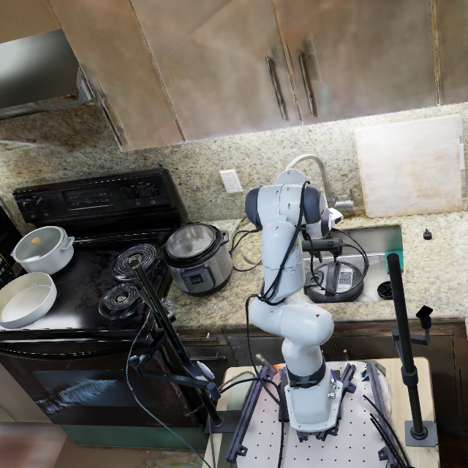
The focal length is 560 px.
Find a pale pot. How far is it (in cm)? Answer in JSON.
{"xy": [56, 260], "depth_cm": 239.8}
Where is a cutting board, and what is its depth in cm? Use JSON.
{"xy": [391, 164], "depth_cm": 208.6}
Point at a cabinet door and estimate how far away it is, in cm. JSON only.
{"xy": [133, 107], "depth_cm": 185.4}
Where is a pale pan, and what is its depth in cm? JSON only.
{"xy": [36, 295], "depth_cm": 235.9}
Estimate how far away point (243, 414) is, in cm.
177.4
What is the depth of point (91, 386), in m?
2.363
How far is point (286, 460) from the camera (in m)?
1.641
